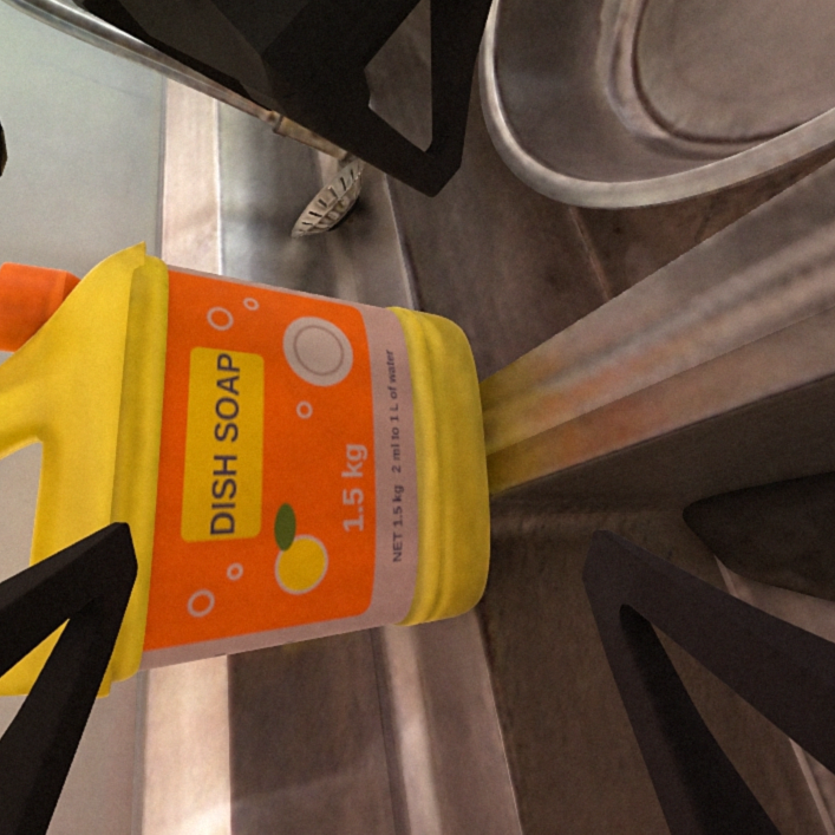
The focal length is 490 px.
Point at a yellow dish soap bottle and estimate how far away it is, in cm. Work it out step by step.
Position in the image: (325, 445)
Edge pixels: (159, 667), (245, 279)
Span in pixels = √((245 - 159)² + (667 - 279)²) = 397 px
Physical span ≈ 14.2 cm
Distance from the camera = focal length × physical span / span in pixels = 490 × 14.2 / 397 = 17.5 cm
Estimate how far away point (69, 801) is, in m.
0.24
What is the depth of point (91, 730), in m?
0.26
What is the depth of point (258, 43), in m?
0.08
